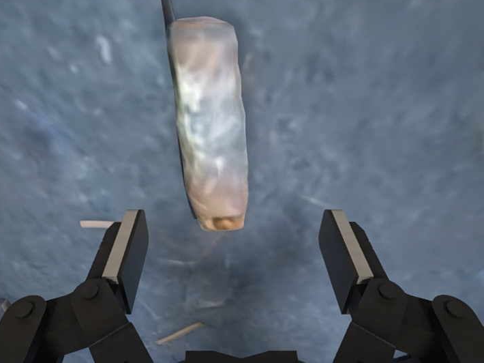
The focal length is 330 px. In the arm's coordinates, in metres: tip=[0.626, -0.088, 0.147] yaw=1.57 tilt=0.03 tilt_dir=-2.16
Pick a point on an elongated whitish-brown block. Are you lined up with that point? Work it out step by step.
Elongated whitish-brown block: at (195, 60)
Going straight down, the gripper lands at: (233, 142)
Error right in the picture ~ -0.022 m
Error up in the picture ~ 0.051 m
Picture right, in the arm's axes = (cos(yaw), sin(yaw)) = (cos(1.57), sin(1.57)) = (0.001, 1.000)
Picture up, in the arm's axes = (-sin(yaw), cos(yaw)) = (-1.000, 0.001)
Move = error right * picture right + error up * picture up = -0.022 * (0.001, 1.000) + 0.051 * (-1.000, 0.001) = (-0.051, -0.022) m
Goal = tip + move = (0.626, -0.088) + (-0.051, -0.022) = (0.575, -0.110) m
Length of the move = sqrt((-0.051)**2 + (-0.022)**2) = 0.056 m
Lined up (within 0.02 m)? 0.056 >= 0.02, so no
